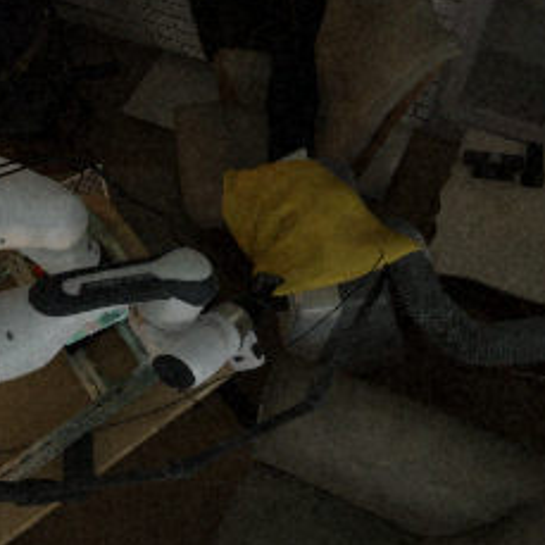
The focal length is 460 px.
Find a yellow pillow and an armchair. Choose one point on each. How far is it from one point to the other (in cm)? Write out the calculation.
Yellow pillow: at (317, 246), depth ≈ 99.3 cm
Armchair: at (365, 67), depth ≈ 125.7 cm
Offset across the image ≈ 55.2 cm
Depth offset = 125.7 − 99.3 = 26.4 cm
Straight-line distance = √(offset across the image² + depth offset²) = √(55.2² + 26.4²) = 61.2 cm
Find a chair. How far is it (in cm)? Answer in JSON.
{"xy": [15, 39], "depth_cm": 184.5}
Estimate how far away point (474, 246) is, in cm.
142.7
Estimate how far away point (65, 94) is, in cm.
200.0
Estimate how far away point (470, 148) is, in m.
1.54
